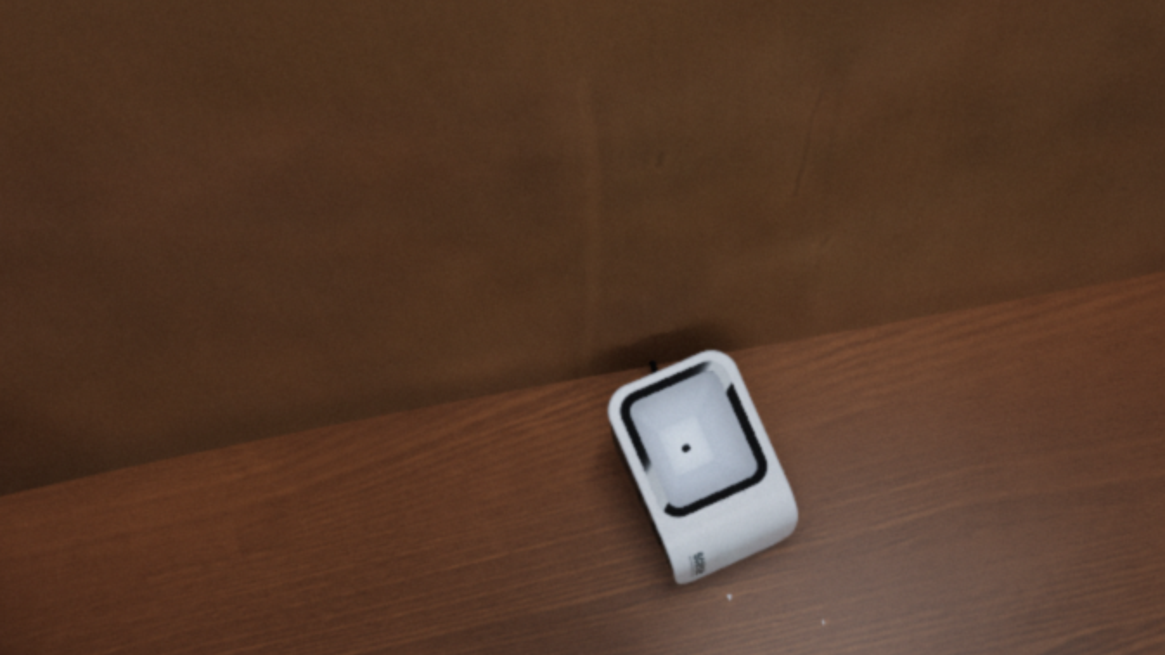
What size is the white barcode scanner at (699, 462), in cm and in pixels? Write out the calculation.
True size ≈ 13.0 cm
Edges: (659, 371), (742, 557)
Size in the image = √((742 - 659)² + (557 - 371)²) = 204 px
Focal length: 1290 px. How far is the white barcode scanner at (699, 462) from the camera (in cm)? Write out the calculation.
Depth = focal length × true size / size in the image = 1290 × 13.0 / 204 = 82.2 cm
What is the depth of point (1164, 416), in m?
0.862
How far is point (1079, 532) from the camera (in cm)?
83.5
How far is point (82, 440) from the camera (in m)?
0.833
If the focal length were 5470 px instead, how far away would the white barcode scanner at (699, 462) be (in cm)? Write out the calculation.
Depth = focal length × true size / size in the image = 5470 × 13.0 / 204 = 348.6 cm
